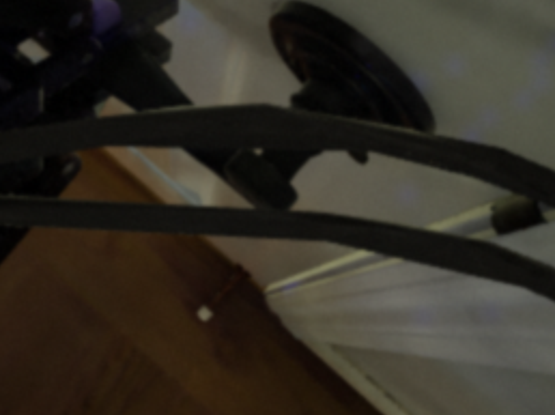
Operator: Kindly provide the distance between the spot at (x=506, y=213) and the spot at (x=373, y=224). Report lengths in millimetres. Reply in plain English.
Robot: In the real scene, the spot at (x=506, y=213) and the spot at (x=373, y=224) are separated by 172 millimetres, point to point.
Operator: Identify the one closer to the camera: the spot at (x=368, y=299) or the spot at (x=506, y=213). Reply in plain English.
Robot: Of the spot at (x=368, y=299) and the spot at (x=506, y=213), nearest the camera position is the spot at (x=506, y=213).
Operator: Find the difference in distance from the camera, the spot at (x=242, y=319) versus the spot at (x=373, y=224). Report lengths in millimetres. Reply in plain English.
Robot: The distance from the camera to the spot at (x=242, y=319) exceeds that to the spot at (x=373, y=224) by 1061 millimetres.
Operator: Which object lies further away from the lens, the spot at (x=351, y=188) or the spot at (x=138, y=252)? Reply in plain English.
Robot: Comparing the spot at (x=351, y=188) with the spot at (x=138, y=252), the object at greater depth is the spot at (x=138, y=252).
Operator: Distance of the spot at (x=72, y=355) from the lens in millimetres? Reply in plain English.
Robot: Looking through the camera, the spot at (x=72, y=355) is about 1181 millimetres away.
